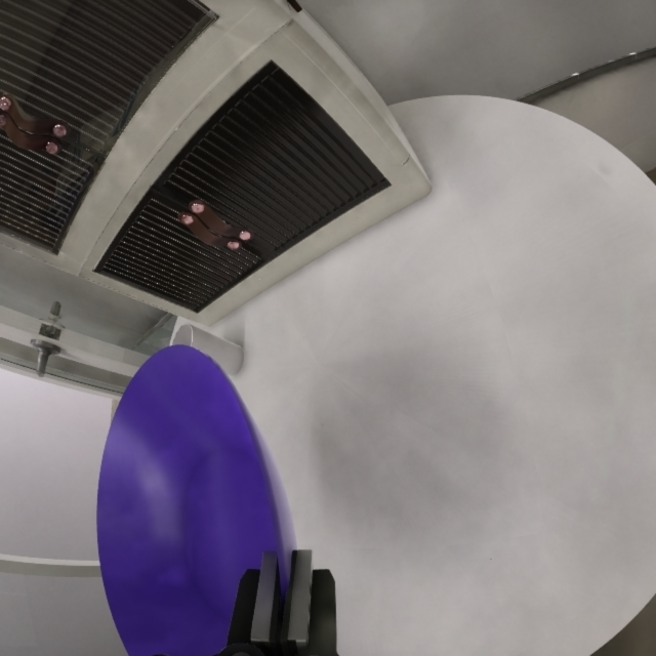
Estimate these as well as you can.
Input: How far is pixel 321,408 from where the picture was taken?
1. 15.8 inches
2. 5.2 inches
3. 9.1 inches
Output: 1
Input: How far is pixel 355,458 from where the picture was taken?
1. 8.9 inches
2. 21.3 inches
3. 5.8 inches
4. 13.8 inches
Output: 4
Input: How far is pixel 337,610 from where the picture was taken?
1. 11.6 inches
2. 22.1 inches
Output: 1
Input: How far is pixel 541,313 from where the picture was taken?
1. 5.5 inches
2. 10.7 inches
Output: 2
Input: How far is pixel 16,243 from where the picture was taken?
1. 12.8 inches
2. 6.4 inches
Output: 1
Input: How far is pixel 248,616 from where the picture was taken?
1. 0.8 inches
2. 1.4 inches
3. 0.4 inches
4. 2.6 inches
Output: 4
